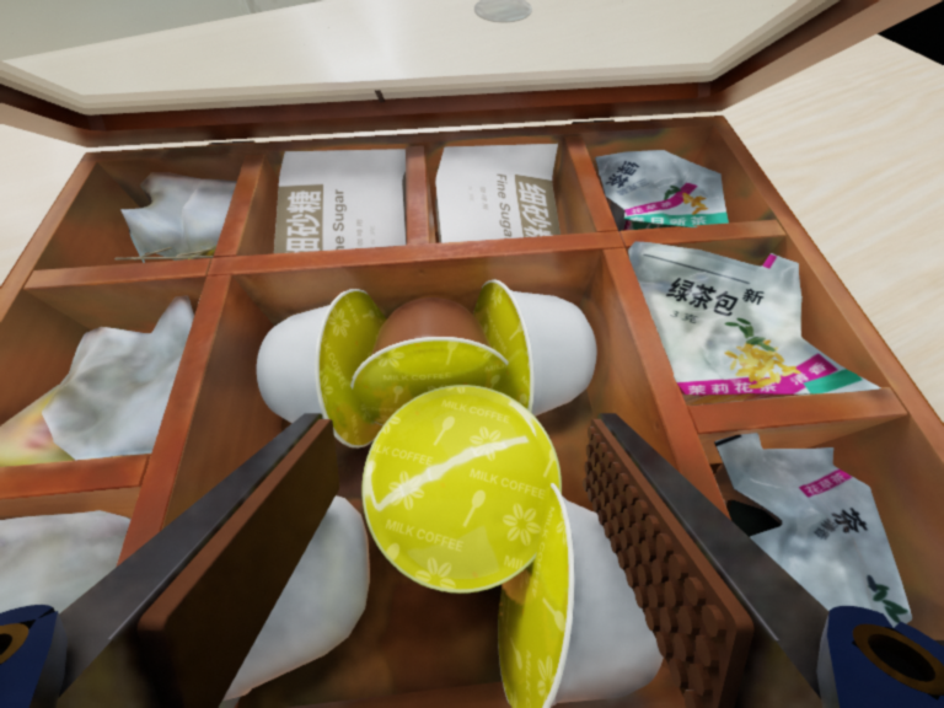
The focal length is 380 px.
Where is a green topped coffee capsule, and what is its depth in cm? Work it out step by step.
Pixel: (460, 449)
Edge pixels: (420, 585), (497, 391)
Size in the image = sqrt((497 - 420)^2 + (585 - 391)^2) = 209 px
True size ≈ 5.4 cm
Depth = focal length * true size / size in the image = 380 * 5.4 / 209 = 9.8 cm
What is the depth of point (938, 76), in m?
0.270
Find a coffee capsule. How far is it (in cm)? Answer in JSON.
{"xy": [556, 352], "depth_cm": 11.4}
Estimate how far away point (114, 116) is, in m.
0.131
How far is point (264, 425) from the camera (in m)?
0.132
